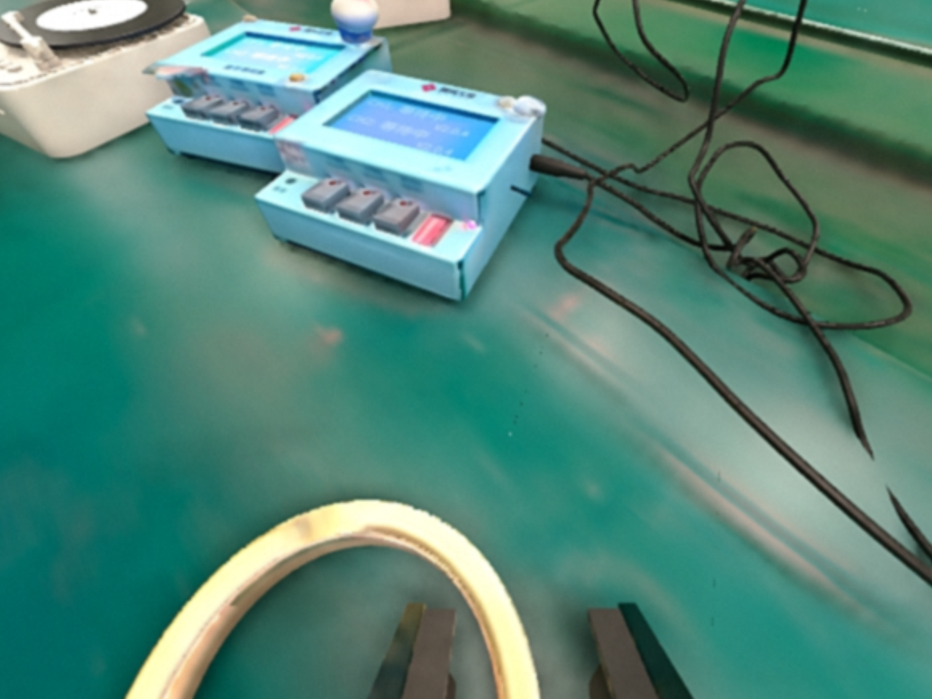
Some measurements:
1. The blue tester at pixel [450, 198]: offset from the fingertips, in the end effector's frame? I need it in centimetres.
left: 2.4 cm, up: 12.7 cm, forward: 5.9 cm
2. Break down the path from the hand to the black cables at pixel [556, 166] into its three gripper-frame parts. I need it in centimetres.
right: 2.3 cm, up: 15.3 cm, forward: 9.5 cm
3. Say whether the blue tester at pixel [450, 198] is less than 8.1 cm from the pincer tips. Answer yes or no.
no
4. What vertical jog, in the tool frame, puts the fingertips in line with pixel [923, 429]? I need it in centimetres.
up: 3.9 cm
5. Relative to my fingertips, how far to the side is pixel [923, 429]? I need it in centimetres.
right: 14.6 cm
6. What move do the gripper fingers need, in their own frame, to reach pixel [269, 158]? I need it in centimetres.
left: 12.7 cm, up: 16.5 cm, forward: 11.5 cm
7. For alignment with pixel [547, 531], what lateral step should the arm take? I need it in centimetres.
right: 0.9 cm
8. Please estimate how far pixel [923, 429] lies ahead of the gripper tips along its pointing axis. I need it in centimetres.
4.9 cm
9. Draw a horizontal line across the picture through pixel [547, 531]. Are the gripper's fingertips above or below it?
below
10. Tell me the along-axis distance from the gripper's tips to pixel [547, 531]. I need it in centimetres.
2.9 cm
